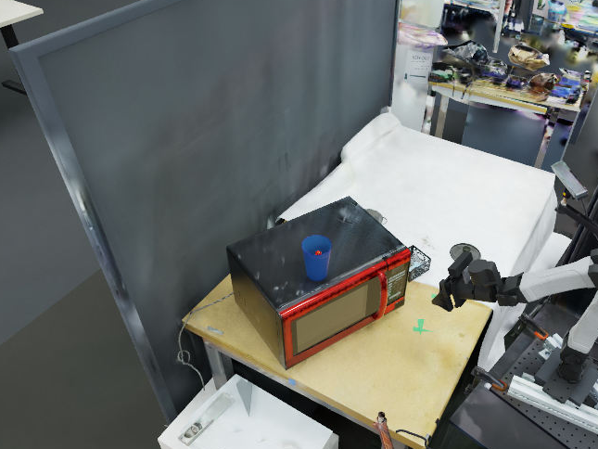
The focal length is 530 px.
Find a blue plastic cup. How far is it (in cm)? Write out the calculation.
Pixel: (310, 244)
Endpoints: (316, 234), (316, 280)
Span in pixels = 280 - 234 = 46 px
Actual span ≈ 13.6 cm
Distance from the camera = focal length × actual span / span in pixels = 530 × 13.6 / 46 = 156.7 cm
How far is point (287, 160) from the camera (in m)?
2.111
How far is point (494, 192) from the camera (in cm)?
241.3
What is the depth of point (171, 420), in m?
2.027
